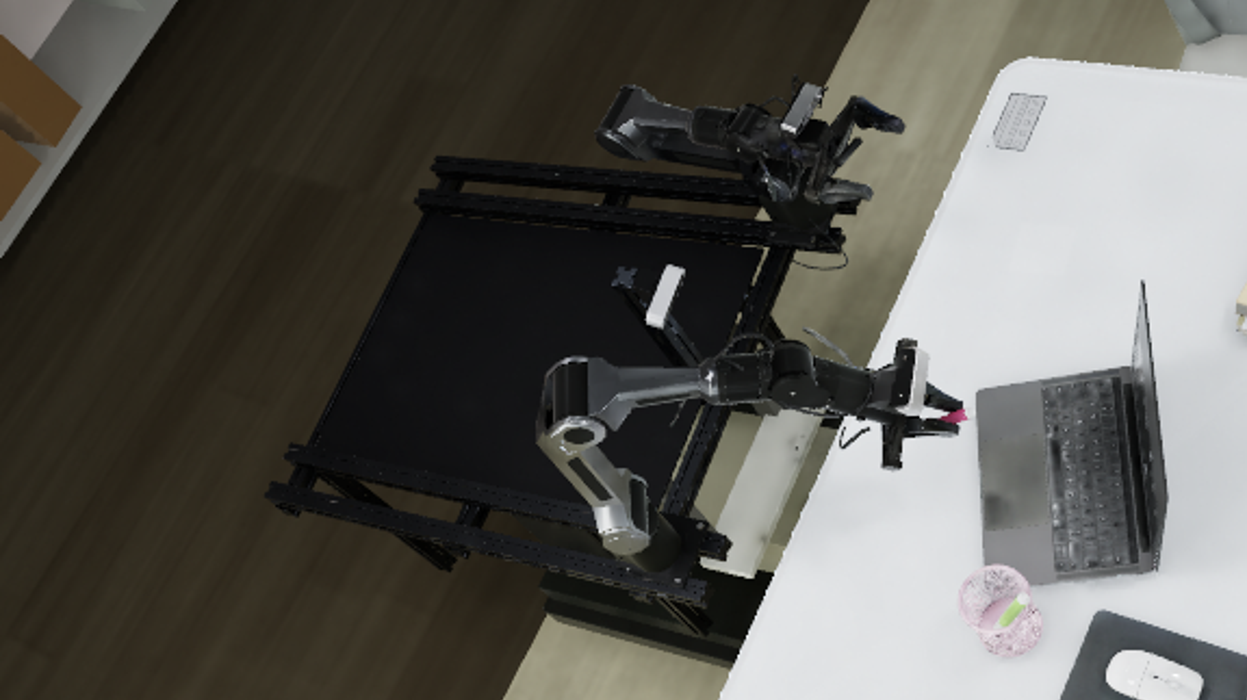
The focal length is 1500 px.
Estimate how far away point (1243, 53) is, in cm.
246.5
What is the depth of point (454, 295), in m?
2.551
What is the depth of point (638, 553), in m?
2.046
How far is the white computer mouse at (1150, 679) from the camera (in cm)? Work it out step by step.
Real size ≈ 10.4 cm
Edges: (1110, 664), (1199, 697)
Size in pixels = √((1199 - 1110)² + (697 - 664)²) = 95 px
Distance = focal length · real size / size in pixels = 1500 · 10.4 / 95 = 164.2 cm
